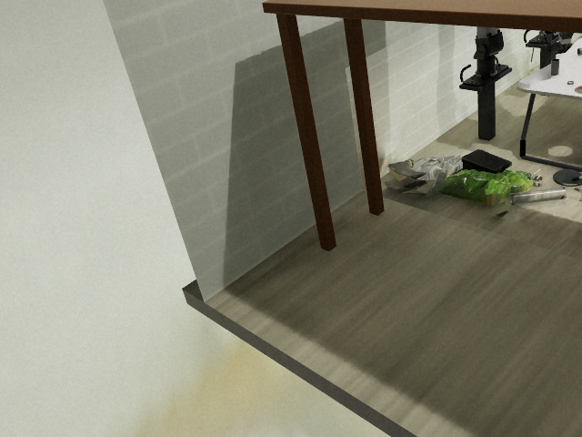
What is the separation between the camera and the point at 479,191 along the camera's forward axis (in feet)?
6.12

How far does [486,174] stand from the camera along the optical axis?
1.93 metres

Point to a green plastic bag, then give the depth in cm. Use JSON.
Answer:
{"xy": [508, 180], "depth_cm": 188.0}

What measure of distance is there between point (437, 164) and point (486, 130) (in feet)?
1.01

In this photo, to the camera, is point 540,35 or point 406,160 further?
point 540,35

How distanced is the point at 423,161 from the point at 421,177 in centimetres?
6.5

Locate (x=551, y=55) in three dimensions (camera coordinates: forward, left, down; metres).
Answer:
(2.360, -1.043, -0.651)

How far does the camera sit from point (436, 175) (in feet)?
6.66

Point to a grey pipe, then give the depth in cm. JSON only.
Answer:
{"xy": [534, 194], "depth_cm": 179.3}

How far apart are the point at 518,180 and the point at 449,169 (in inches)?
10.09

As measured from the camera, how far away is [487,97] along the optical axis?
2.12 m

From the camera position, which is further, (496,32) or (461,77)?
(461,77)

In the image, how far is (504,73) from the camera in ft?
6.92

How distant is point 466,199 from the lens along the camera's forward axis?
1893 mm

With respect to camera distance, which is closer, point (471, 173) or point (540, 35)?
point (471, 173)

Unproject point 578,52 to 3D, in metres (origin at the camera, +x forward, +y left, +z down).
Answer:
(2.126, -1.039, -0.597)

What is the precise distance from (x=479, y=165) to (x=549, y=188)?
0.803ft

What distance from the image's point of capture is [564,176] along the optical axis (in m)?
1.89

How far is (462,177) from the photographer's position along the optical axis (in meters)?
1.95
